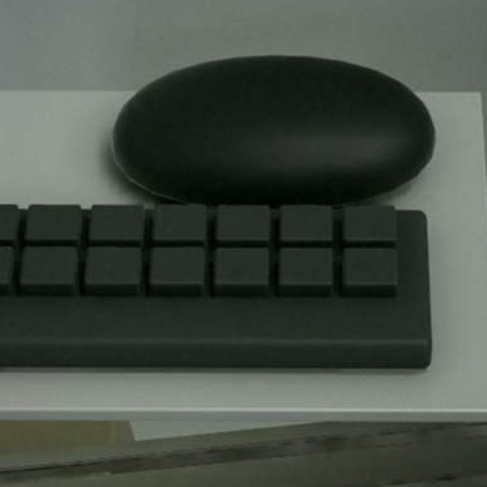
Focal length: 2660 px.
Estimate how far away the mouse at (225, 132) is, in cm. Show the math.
True span ≈ 10.1 cm
Edges: (112, 132), (435, 132)
Apparent span = 435 - 112 = 323 px
Depth = focal length · true span / apparent span = 2660 · 10.1 / 323 = 83.2 cm
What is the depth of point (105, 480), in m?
1.170
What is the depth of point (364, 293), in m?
0.780
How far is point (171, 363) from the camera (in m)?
0.773
